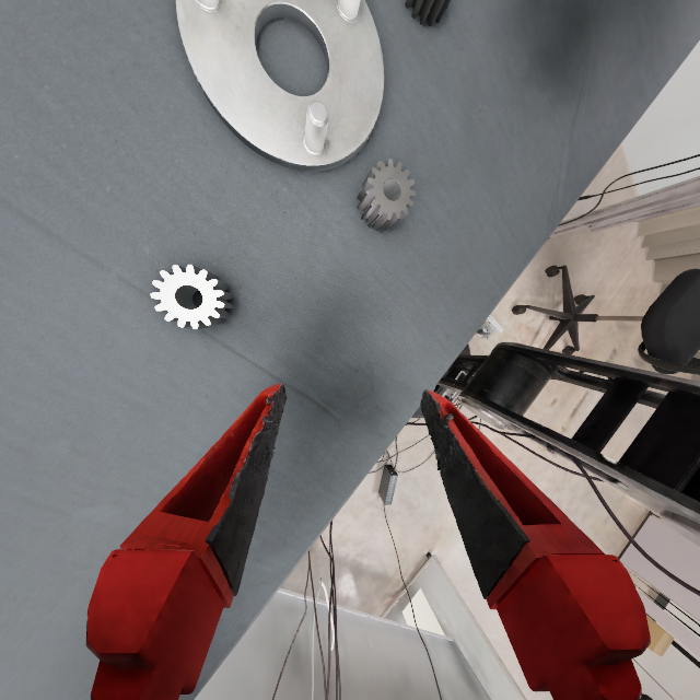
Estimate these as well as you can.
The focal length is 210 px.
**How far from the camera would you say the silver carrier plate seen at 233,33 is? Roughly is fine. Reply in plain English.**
The camera's distance to the silver carrier plate seen at 233,33 comes out to 13 cm.

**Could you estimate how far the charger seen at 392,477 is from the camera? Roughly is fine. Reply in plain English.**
The scene depth at the charger seen at 392,477 is 126 cm.

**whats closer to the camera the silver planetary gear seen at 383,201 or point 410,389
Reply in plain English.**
Weighing the silver planetary gear seen at 383,201 against point 410,389 for camera distance, the nearer is the silver planetary gear seen at 383,201.

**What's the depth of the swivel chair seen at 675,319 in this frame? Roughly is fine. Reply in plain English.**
The estimated depth of the swivel chair seen at 675,319 from the camera is 94 cm.

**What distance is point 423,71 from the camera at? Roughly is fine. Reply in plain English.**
The estimated depth of point 423,71 from the camera is 18 cm.

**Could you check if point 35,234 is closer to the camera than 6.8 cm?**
No

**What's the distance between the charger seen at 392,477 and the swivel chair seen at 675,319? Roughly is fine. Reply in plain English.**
The distance of the charger seen at 392,477 from the swivel chair seen at 675,319 is about 154 cm.

